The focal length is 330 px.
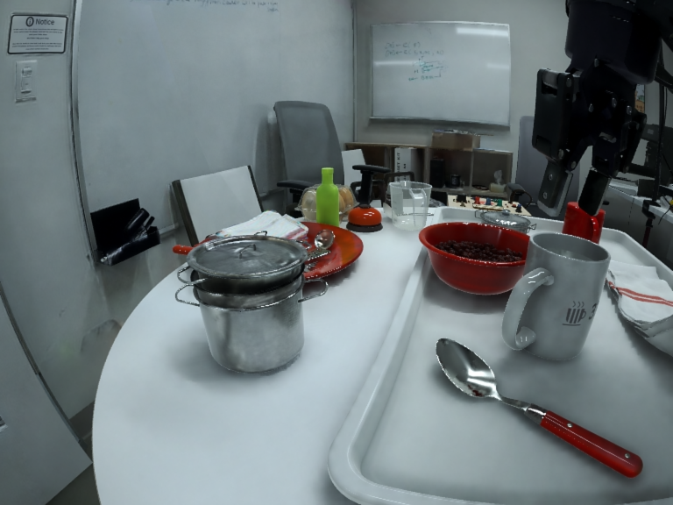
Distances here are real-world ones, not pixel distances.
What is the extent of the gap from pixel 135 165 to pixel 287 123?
860 mm

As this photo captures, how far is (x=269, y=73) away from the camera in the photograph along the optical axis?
1.604 metres

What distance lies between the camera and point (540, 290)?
0.794ft

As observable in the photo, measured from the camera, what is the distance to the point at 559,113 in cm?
16.2

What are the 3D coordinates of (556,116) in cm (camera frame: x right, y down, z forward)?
(13.9, -8.6, 16.5)

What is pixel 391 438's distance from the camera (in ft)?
0.619

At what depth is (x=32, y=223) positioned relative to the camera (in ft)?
2.202

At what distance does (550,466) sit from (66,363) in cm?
123.7

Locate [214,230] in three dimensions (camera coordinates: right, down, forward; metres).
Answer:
(-0.499, -0.091, 1.290)

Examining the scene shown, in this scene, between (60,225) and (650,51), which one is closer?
(650,51)

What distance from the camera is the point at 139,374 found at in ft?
0.794

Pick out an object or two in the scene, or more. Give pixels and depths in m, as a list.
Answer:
- red-handled spoon (461, 373): 0.237 m
- steel container (274, 348): 0.251 m
- red bowl (429, 236): 0.431 m
- saucepan (252, 302): 0.230 m

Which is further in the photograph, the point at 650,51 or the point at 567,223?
the point at 567,223

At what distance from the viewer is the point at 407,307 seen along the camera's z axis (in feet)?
0.994

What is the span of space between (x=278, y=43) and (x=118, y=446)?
196.9 cm

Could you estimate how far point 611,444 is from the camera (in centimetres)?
13.7

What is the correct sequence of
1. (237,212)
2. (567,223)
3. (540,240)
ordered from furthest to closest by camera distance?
(237,212)
(567,223)
(540,240)

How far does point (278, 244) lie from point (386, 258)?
235mm
